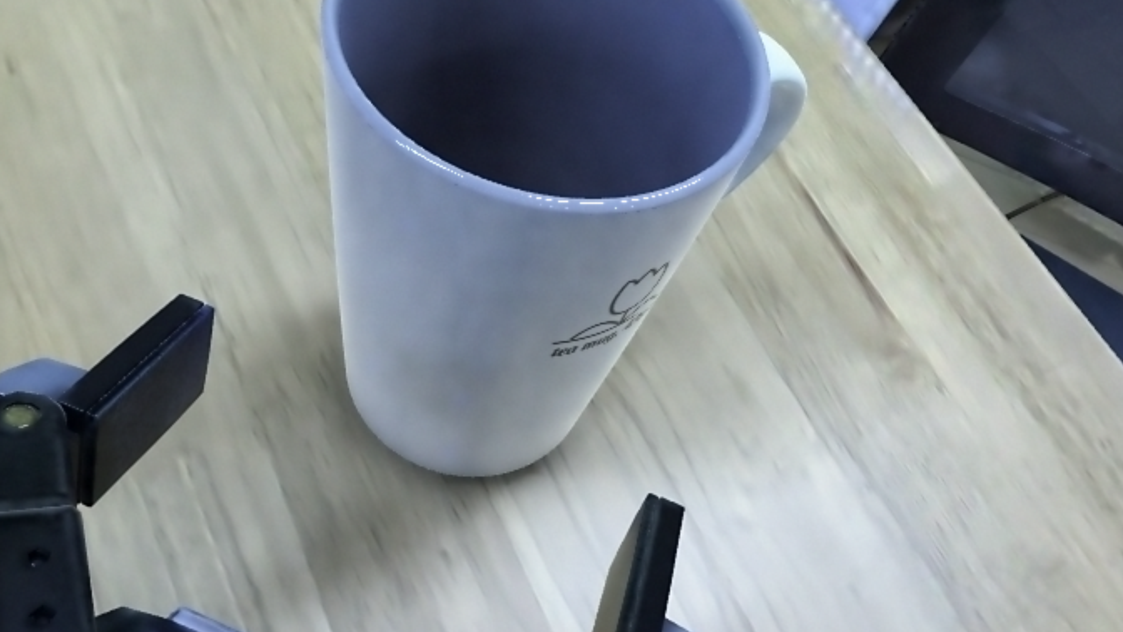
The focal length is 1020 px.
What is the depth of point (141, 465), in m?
0.262
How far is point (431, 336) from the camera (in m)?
0.210
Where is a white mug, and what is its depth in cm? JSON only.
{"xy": [457, 76], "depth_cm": 24.2}
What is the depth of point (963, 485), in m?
0.306
